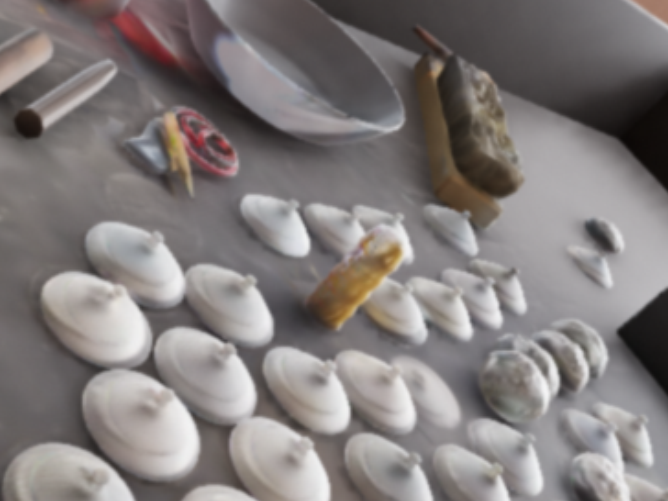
Which would the camera see as farther away: the spot at x=265, y=334 or the spot at x=256, y=221?

The spot at x=256, y=221.

depth check: the white lid located at x=261, y=217 vs the spot at x=153, y=459, which is farther

The white lid located at x=261, y=217.

Compute the depth of the large round grey container located at x=270, y=50 in camera coordinates.

439mm.

From where the camera is, is the spot at x=177, y=443 the more distant one compared to the spot at x=309, y=366? Reply YES or NO.

NO.

